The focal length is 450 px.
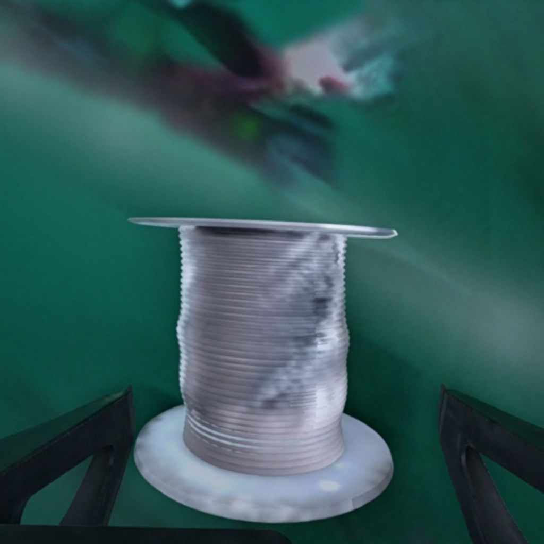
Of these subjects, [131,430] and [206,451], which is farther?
[131,430]

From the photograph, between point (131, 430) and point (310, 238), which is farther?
point (131, 430)

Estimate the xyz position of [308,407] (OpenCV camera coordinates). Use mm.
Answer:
(8, 30, 101)

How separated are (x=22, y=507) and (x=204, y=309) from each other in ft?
0.163

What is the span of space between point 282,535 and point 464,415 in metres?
0.076

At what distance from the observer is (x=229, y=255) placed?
3.86 inches

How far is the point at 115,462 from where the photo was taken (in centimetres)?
12.4

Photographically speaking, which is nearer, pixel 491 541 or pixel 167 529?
pixel 167 529

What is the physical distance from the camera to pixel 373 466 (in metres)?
0.108

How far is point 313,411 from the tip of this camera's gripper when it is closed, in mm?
40

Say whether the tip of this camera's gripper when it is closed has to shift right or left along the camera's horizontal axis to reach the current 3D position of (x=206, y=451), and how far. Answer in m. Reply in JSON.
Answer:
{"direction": "left", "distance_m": 0.019}

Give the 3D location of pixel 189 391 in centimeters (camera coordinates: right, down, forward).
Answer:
(-1.9, 2.8, 10.8)

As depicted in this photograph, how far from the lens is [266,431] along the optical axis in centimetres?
10.0

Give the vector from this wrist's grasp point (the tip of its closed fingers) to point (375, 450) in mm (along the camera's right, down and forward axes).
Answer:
(23, 4, -23)

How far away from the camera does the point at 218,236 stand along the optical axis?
98mm

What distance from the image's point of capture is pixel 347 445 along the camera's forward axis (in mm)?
118

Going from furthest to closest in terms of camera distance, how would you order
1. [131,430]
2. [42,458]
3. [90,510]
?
[131,430] → [90,510] → [42,458]

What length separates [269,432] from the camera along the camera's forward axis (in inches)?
3.94

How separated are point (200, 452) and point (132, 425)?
40mm

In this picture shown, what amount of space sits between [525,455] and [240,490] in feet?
0.193

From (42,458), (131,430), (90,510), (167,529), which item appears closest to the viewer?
(167,529)

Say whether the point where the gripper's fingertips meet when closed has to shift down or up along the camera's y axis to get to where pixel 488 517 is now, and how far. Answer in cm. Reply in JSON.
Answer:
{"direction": "down", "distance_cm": 1.9}

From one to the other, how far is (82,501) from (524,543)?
0.110 metres

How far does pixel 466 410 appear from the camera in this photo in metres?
0.118

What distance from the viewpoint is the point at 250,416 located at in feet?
0.326

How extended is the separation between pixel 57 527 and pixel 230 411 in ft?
0.145

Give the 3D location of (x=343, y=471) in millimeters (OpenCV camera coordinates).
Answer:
(16, 46, 105)
